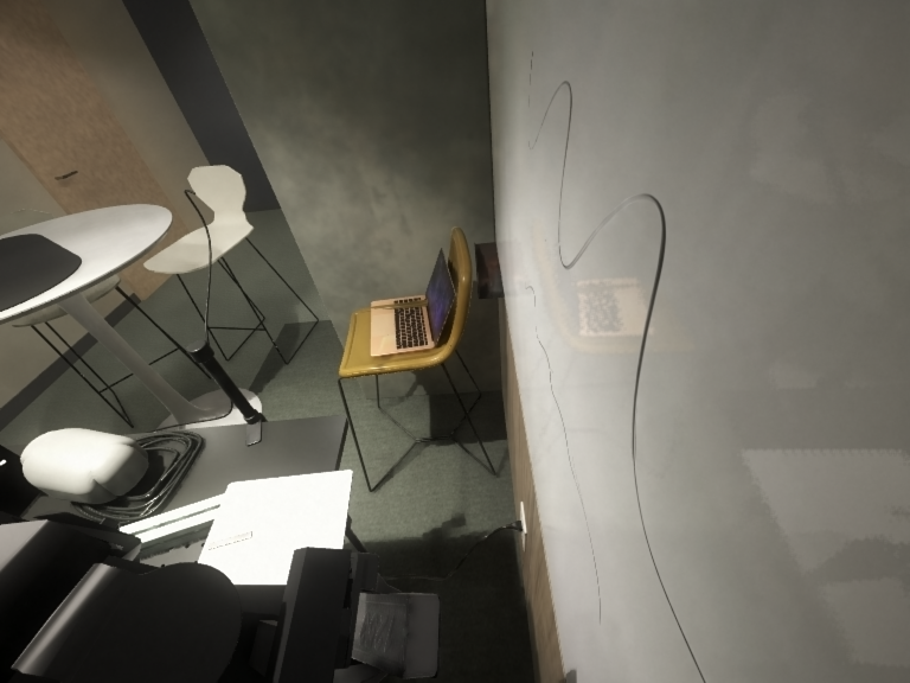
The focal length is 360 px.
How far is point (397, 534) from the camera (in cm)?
146.7
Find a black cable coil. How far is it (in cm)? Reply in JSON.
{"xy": [122, 512], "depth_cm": 62.2}
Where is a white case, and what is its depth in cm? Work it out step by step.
Pixel: (106, 465)
Edge pixels: (78, 502), (88, 429)
Apparent size = √((88 - 78)² + (502 - 429)²) = 74 px
True size ≈ 12.1 cm
Distance from the camera = focal length · true size / apparent size = 360 · 12.1 / 74 = 58.9 cm
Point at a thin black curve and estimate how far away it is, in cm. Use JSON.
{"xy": [633, 448], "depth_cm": 17.6}
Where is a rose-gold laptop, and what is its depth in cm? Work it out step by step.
Pixel: (399, 326)
Edge pixels: (371, 350), (453, 285)
Apparent size = √((453 - 371)² + (350 - 285)²) = 105 px
True size ≈ 34.0 cm
Distance from the camera = focal length · true size / apparent size = 360 · 34.0 / 105 = 116.6 cm
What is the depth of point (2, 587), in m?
0.174
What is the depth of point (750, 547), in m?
0.099
